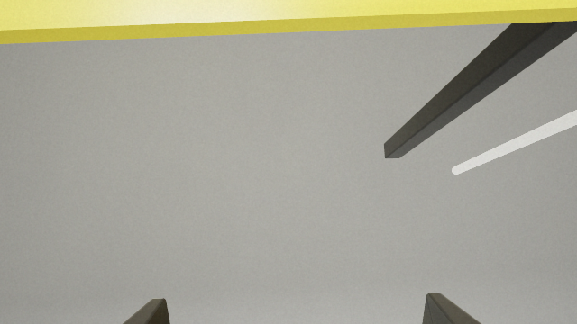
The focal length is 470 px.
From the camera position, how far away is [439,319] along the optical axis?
9.3cm

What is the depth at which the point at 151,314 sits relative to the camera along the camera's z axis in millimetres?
92

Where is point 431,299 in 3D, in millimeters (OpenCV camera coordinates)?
(30, 29, 98)

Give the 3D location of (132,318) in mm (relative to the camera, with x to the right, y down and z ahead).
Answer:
(-30, 30, 91)

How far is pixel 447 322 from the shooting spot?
0.290 ft

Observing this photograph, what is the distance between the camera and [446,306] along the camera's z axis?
0.305ft

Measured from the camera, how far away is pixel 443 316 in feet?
0.298

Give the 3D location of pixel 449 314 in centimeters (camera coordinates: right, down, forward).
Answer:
(3.0, 2.9, 8.9)

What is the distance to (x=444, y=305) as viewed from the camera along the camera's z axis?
0.094 meters

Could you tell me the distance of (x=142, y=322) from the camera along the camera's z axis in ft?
0.290

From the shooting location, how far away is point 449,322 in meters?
0.087

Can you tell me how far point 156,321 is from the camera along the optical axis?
9.5cm

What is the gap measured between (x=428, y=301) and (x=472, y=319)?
14 mm
